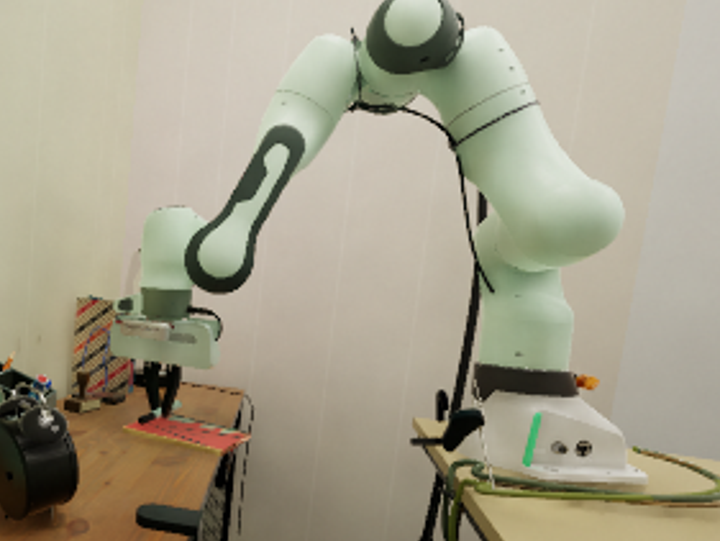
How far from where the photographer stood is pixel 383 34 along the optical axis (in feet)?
2.436

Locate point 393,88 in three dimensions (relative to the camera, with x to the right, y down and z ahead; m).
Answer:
(0.016, -0.247, 0.817)

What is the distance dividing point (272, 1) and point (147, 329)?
3.508ft

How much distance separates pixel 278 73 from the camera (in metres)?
1.397

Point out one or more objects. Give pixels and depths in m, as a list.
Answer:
- red notebook (165, 429): 0.714 m
- black rounded slab (172, 516): 0.416 m
- black alarm clock (39, 444): 0.349 m

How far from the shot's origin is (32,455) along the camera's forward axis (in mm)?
338

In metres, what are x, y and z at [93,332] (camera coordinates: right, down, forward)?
(-0.581, 0.134, 0.925)

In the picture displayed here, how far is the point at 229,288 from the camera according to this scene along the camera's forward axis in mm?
679

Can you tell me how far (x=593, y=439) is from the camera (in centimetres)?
78.4

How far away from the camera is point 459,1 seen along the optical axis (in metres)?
1.489

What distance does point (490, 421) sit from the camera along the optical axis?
78.1 centimetres

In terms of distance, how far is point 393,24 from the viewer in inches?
29.12
